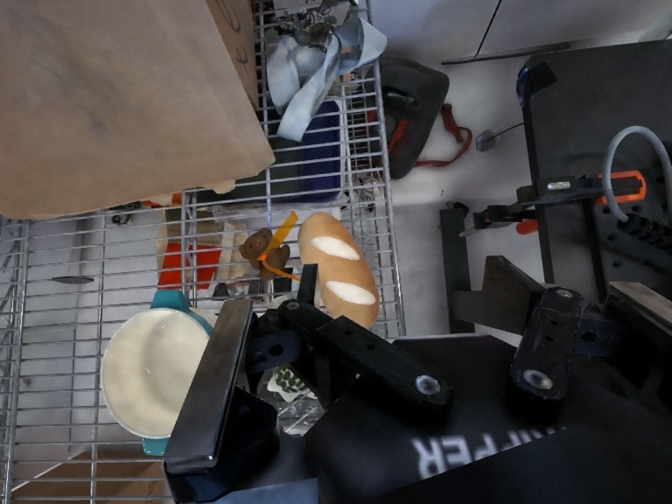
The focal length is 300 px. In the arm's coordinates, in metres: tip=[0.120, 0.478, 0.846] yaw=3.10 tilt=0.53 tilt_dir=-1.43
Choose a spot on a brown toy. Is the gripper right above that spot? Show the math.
Brown toy: at (270, 265)
Spot straight below the gripper: (376, 287)
Gap right in the image ≈ -0.127 m
Gap up in the image ≈ 0.021 m
Image right, in the arm's axes = (cos(yaw), sin(yaw)) = (cos(3.10), sin(3.10)) = (-0.999, 0.042)
Image up, in the arm's axes = (-sin(yaw), cos(yaw)) = (-0.042, -0.999)
Move = gap right · image right + gap up · image up = -0.127 · (-0.999, 0.042) + 0.021 · (-0.042, -0.999) = (0.126, -0.026) m
Target = tip + move = (0.120, 0.478) + (0.126, -0.026) = (0.246, 0.452) m
Distance to move = √(0.126² + (-0.026)²) = 0.129 m
Lined up (within 0.02 m)? 0.129 ≥ 0.02, so no
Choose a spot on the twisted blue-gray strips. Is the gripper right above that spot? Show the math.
Twisted blue-gray strips: at (311, 96)
Spot straight below the gripper: (376, 287)
Gap right in the image ≈ -0.076 m
Gap up in the image ≈ 0.227 m
Image right, in the arm's axes = (cos(yaw), sin(yaw)) = (cos(3.10), sin(3.10)) = (-0.999, 0.042)
Image up, in the arm's axes = (-sin(yaw), cos(yaw)) = (-0.042, -0.999)
Move = gap right · image right + gap up · image up = -0.076 · (-0.999, 0.042) + 0.227 · (-0.042, -0.999) = (0.066, -0.230) m
Target = tip + move = (0.120, 0.478) + (0.066, -0.230) = (0.186, 0.248) m
Distance to move = √(0.066² + (-0.230)²) = 0.239 m
Lined up (within 0.02 m)? 0.239 ≥ 0.02, so no
